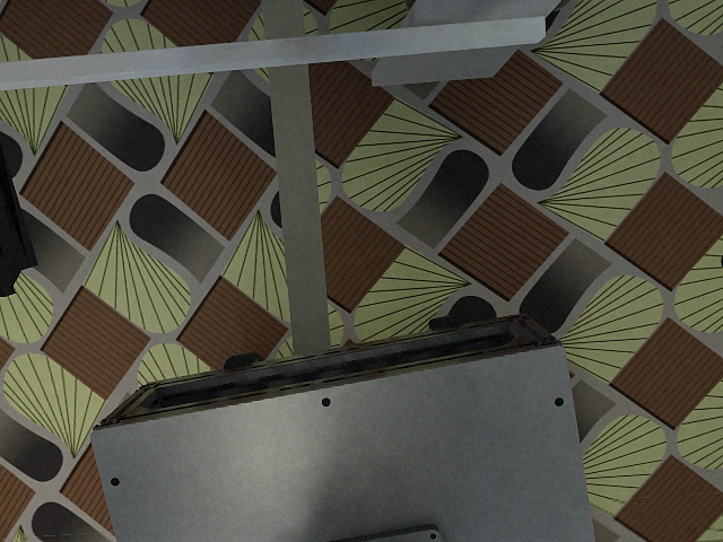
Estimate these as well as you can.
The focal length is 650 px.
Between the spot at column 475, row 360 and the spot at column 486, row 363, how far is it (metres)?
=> 0.012 metres
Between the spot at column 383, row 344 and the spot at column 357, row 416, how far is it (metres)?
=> 0.150 metres
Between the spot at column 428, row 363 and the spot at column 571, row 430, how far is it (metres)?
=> 0.165 metres
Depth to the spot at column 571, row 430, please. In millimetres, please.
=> 685 millimetres
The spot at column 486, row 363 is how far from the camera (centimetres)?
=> 67.7 centimetres
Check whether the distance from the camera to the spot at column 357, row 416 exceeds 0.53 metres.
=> yep
